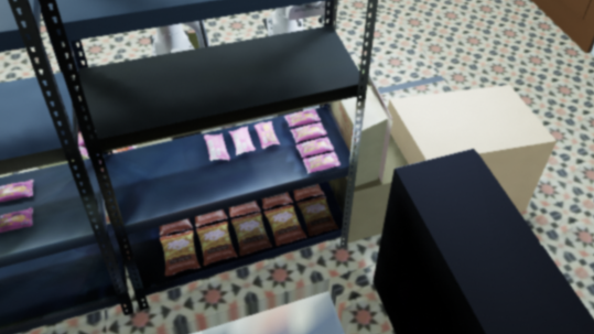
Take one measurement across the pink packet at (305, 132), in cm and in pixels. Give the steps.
Physical size: about 12.4 cm
Endpoints: (293, 136), (322, 128)
Apparent size = sqrt((322 - 293)^2 + (136 - 128)^2) = 30 px
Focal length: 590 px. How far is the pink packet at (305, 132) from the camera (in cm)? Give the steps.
Distance from the camera = focal length * physical size / apparent size = 590 * 12.4 / 30 = 243.9 cm
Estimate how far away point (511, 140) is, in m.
2.536
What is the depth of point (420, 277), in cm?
200.1
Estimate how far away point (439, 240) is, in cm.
183.6
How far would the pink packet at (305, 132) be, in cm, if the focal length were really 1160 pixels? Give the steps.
Distance from the camera = focal length * physical size / apparent size = 1160 * 12.4 / 30 = 479.5 cm
